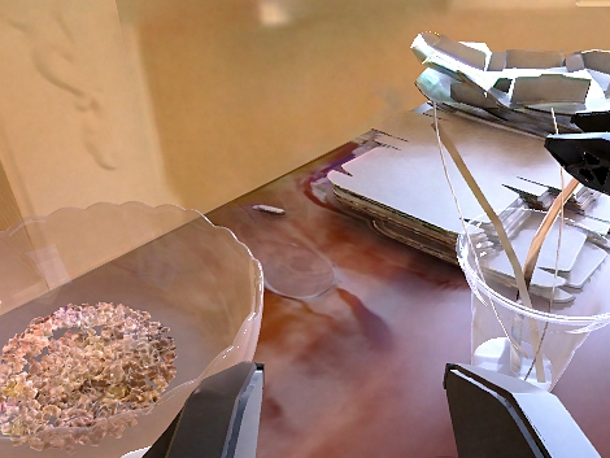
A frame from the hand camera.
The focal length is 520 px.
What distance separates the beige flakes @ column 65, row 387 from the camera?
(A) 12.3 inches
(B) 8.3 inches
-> A
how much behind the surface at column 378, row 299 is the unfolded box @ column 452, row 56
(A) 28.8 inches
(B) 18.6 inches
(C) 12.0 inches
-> C
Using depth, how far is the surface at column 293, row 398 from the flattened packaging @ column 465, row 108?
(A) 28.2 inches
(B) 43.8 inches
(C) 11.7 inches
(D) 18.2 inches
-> D
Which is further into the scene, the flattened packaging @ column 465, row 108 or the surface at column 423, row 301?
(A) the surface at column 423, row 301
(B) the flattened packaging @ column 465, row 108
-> B
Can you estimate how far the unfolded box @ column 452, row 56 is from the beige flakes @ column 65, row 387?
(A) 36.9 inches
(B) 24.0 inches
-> B
